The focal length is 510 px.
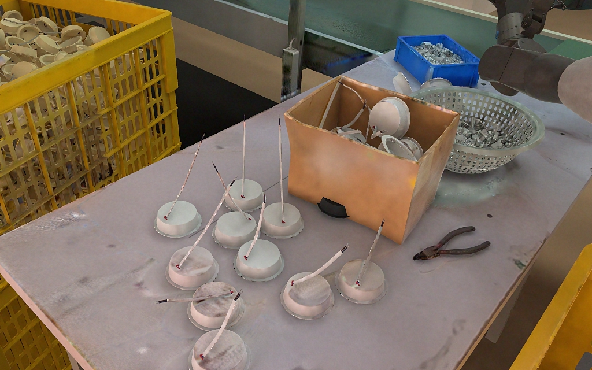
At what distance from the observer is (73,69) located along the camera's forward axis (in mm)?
1155

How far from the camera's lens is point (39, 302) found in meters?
0.659

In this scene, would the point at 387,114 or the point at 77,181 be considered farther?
the point at 77,181

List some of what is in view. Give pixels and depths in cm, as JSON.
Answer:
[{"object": "lamp housing", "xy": [357, 276], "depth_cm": 70.1}, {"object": "pale green basket", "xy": [521, 147], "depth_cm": 85.5}]

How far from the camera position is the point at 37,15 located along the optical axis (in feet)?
5.358

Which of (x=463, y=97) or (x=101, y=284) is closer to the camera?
(x=101, y=284)

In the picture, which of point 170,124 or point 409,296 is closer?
point 409,296

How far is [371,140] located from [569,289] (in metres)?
0.419

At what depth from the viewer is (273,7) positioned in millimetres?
1930

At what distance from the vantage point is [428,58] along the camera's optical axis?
129.9 centimetres

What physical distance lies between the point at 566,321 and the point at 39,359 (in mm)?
1253

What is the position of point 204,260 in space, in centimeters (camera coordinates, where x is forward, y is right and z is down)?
(70.8, -12.8, 10.5)

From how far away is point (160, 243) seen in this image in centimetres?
75.9

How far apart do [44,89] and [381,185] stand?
0.777m

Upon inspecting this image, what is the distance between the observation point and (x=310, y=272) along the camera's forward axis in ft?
2.304

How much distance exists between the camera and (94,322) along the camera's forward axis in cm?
63.8

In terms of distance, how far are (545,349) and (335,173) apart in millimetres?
371

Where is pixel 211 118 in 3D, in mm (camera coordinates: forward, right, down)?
(2759, -456, -362)
